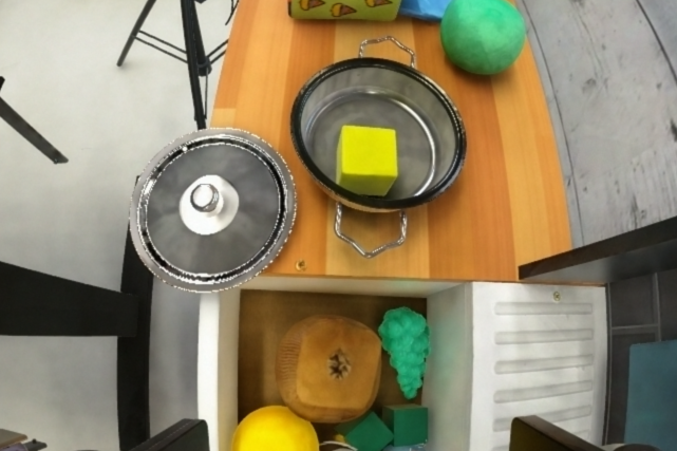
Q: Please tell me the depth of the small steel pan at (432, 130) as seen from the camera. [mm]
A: 226 millimeters
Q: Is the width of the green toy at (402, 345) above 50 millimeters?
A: no
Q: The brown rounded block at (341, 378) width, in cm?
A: 7.2 centimeters
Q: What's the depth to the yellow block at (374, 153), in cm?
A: 18.6 centimeters
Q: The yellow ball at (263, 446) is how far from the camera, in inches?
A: 8.5 inches
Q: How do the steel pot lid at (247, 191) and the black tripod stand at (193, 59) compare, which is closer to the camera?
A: the steel pot lid
